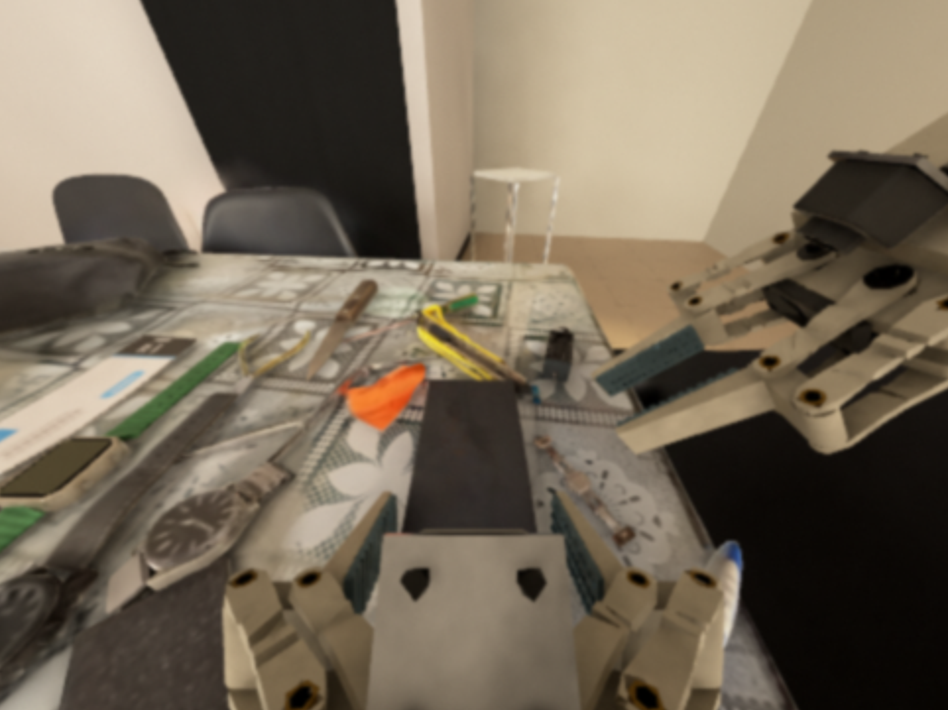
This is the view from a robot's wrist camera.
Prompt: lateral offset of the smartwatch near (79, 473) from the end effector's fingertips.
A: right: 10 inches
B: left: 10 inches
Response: B

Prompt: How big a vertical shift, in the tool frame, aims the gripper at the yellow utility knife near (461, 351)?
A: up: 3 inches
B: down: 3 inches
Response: A

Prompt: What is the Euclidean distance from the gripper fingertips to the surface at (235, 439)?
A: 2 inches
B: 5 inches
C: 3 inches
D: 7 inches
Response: D

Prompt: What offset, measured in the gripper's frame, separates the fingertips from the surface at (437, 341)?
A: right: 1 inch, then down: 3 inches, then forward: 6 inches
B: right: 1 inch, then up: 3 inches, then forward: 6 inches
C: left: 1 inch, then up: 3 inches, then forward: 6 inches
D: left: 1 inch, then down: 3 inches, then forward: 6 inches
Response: C

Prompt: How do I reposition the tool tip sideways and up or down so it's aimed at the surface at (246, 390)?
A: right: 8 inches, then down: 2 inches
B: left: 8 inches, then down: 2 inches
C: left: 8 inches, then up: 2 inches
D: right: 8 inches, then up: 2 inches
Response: C

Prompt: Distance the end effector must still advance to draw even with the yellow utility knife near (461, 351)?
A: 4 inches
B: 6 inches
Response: B

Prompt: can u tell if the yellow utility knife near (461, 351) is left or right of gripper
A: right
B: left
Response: B

